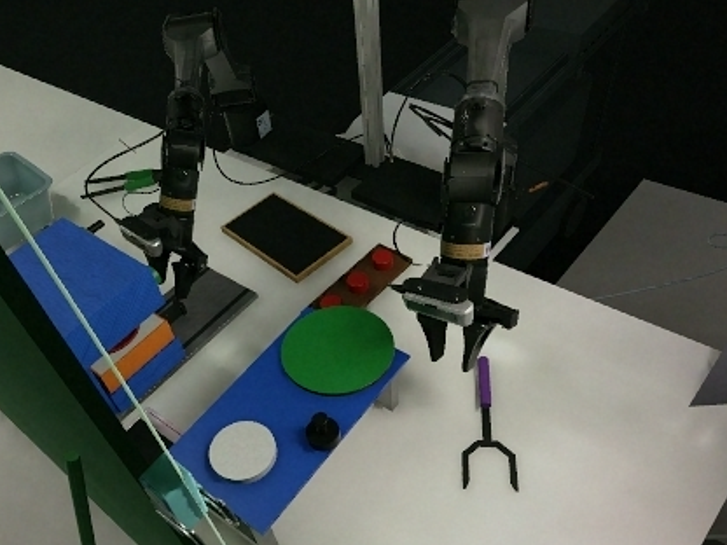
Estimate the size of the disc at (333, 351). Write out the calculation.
True size ≈ 15.4 cm
Edge pixels: (281, 351), (394, 351)
Size in the image = 394 − 281 = 113 px
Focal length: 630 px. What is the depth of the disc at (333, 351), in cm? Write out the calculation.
Depth = focal length × true size ÷ size in the image = 630 × 15.4 ÷ 113 = 85.9 cm
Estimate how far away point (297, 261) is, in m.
1.153
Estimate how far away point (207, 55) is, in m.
1.029
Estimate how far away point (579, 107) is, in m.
1.809
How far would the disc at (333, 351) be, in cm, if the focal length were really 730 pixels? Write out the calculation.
Depth = focal length × true size ÷ size in the image = 730 × 15.4 ÷ 113 = 99.5 cm
